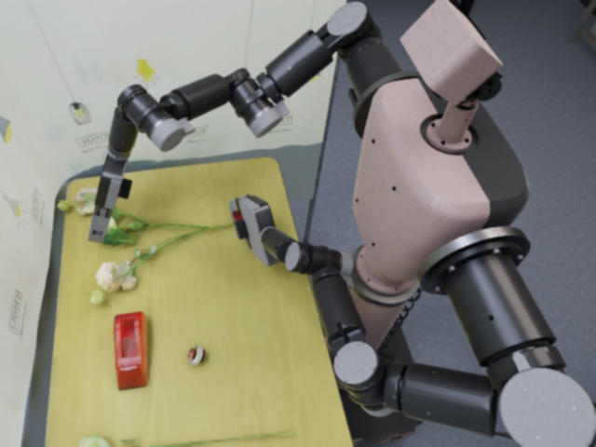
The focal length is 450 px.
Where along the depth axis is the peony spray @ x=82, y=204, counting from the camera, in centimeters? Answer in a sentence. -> The distance from the camera to the peony spray @ x=82, y=204 is 117 centimetres.
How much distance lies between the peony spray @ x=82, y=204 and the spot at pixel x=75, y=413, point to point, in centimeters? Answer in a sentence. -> distance from the peony spray @ x=82, y=204 to the spot at pixel x=75, y=413 is roughly 51 centimetres
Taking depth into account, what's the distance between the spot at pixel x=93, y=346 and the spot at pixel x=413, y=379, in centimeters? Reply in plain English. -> Straight-line distance, the spot at pixel x=93, y=346 to the spot at pixel x=413, y=379: 71 centimetres.
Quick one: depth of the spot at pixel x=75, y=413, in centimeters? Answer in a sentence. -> The camera is separated from the spot at pixel x=75, y=413 by 93 centimetres.
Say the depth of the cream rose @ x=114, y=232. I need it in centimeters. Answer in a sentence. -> The estimated depth of the cream rose @ x=114, y=232 from the camera is 115 centimetres.
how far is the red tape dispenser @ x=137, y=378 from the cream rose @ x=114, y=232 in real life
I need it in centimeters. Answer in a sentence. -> The actual distance between the cream rose @ x=114, y=232 and the red tape dispenser @ x=137, y=378 is close to 39 centimetres.
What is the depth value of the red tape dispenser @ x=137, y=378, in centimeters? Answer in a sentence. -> The distance from the camera to the red tape dispenser @ x=137, y=378 comes out to 96 centimetres.
